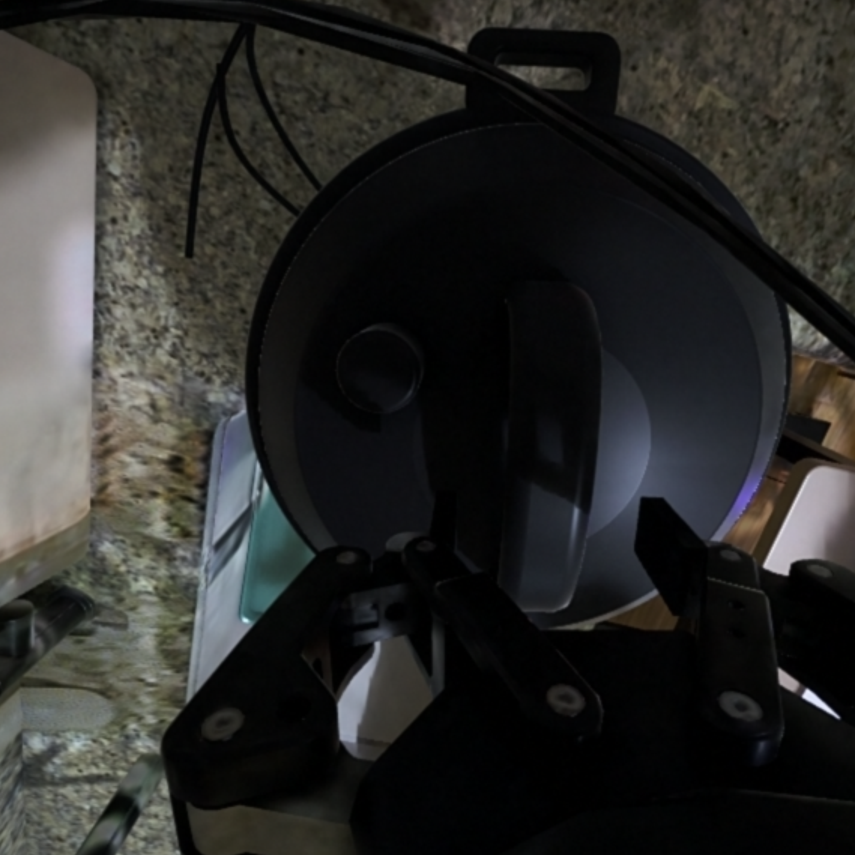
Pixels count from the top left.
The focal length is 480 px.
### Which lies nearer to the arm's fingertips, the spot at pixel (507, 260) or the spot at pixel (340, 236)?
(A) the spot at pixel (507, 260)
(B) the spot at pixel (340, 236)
A

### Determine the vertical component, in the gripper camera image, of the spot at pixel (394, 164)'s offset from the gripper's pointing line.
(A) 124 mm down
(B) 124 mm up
B

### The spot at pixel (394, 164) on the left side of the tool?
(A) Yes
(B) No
A

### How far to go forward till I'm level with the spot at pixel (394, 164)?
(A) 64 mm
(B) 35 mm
A

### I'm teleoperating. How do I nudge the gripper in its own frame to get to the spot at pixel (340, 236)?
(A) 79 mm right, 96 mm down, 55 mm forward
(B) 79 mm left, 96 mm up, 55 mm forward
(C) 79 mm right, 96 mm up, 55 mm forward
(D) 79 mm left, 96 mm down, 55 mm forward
B

